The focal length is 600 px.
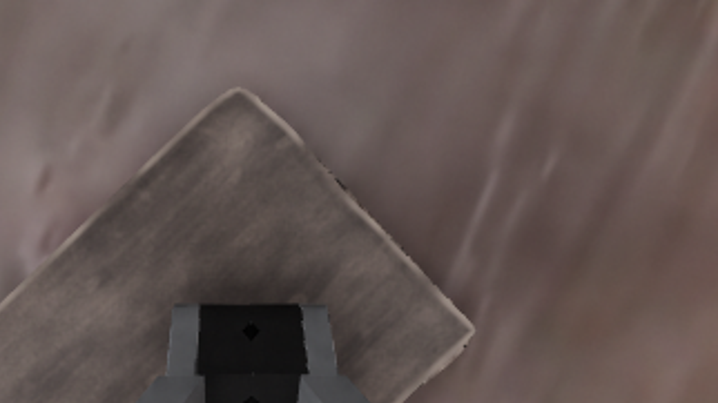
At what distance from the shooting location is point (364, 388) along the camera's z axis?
0.137m

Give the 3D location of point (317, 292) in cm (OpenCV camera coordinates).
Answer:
(-1.0, 2.0, 13.3)

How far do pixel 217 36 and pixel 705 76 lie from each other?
105 millimetres

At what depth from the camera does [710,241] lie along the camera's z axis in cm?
15.2

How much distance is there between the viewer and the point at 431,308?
138 mm

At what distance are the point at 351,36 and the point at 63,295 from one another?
84 millimetres

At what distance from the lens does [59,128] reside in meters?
0.121

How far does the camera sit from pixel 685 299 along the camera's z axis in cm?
15.2

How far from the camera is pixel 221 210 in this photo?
0.127m

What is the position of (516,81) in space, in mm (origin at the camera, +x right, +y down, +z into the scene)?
(32, -26, 139)

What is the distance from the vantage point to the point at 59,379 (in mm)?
124

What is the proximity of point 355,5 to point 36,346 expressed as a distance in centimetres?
10.2

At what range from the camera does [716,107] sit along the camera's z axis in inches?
5.86

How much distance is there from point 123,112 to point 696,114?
0.124m

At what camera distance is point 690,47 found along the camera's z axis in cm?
14.6

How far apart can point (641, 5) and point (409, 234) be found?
6.9 cm

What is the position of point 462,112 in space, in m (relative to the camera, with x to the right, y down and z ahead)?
(0.021, -0.019, 0.138)

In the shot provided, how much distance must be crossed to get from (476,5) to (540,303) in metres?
0.067
